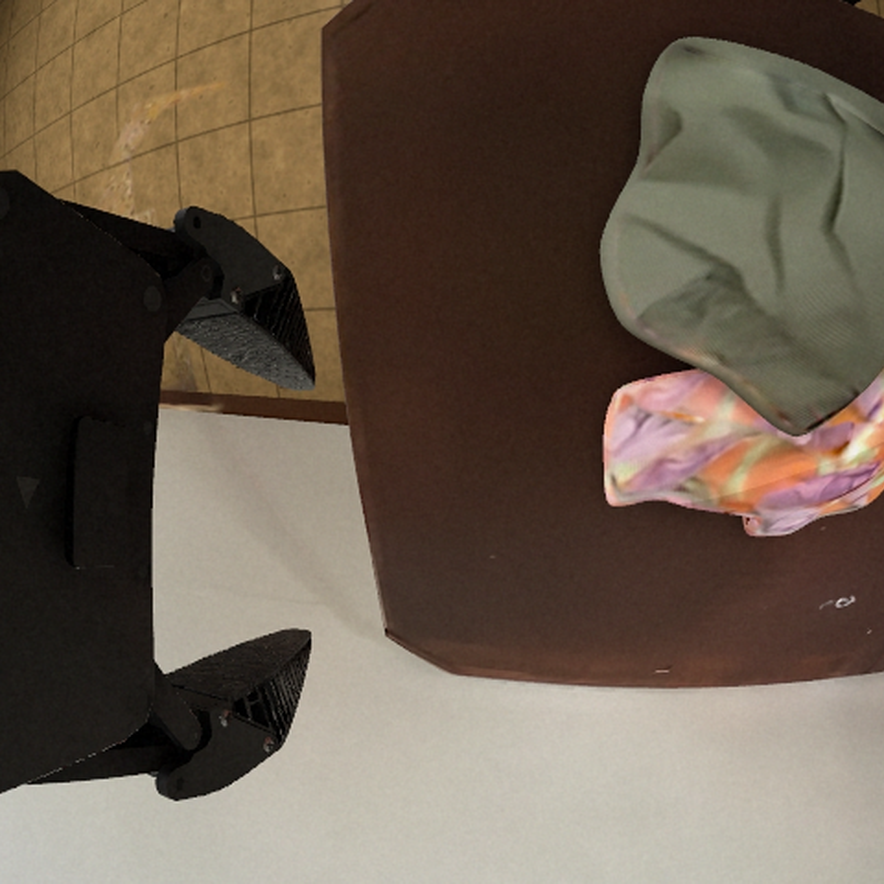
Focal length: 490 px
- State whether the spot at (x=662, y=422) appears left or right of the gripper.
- Right
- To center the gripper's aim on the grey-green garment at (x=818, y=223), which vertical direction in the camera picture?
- Up
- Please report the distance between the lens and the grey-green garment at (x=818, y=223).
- 9.3 inches
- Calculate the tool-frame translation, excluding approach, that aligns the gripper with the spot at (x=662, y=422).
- Right 7.4 inches / up 2.6 inches
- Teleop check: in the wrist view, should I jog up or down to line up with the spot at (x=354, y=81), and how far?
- Up 12.9 inches
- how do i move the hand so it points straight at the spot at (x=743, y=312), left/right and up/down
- Right 8.9 inches / up 4.8 inches
